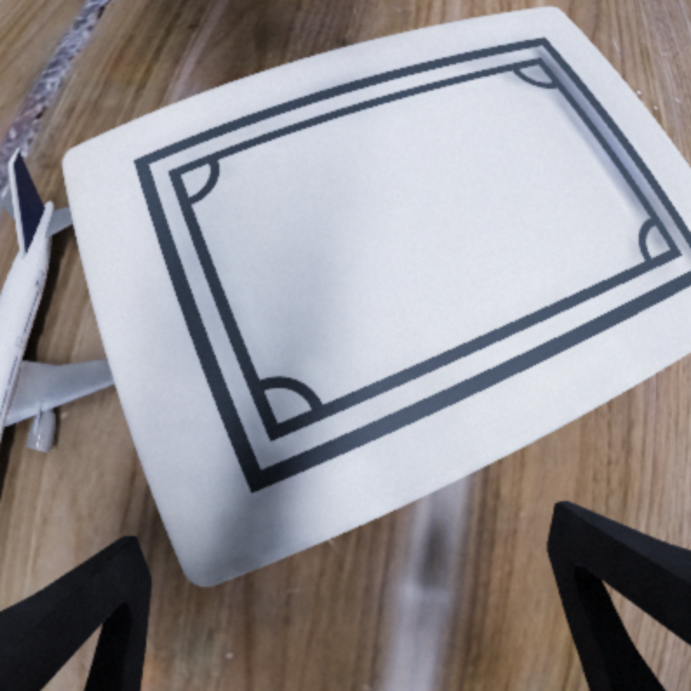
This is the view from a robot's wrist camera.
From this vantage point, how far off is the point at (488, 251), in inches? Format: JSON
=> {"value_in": 4.7}
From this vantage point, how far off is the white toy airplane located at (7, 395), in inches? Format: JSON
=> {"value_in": 6.8}
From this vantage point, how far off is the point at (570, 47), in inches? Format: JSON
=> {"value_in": 5.6}
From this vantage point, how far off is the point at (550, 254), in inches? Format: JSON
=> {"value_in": 4.7}
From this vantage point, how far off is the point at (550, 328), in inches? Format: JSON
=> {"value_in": 4.5}
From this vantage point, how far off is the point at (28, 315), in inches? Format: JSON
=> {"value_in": 7.1}
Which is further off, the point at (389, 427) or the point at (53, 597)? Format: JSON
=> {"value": "point at (389, 427)"}
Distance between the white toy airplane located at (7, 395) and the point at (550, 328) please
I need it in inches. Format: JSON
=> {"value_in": 7.0}
